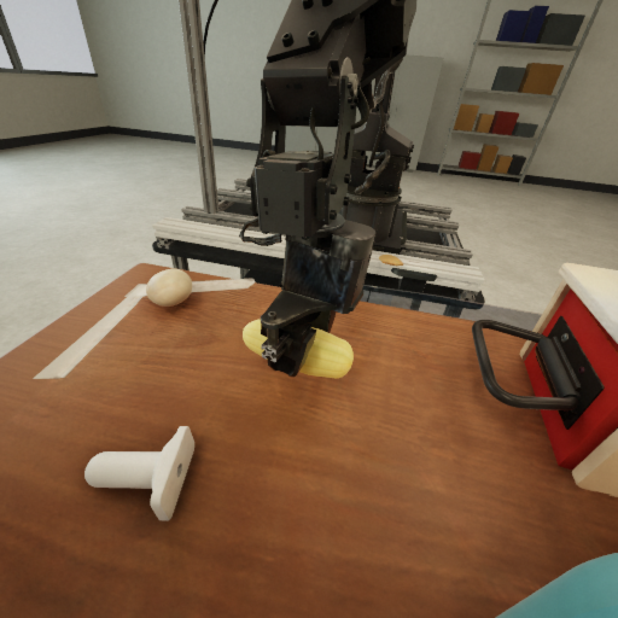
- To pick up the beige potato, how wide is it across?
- 5cm
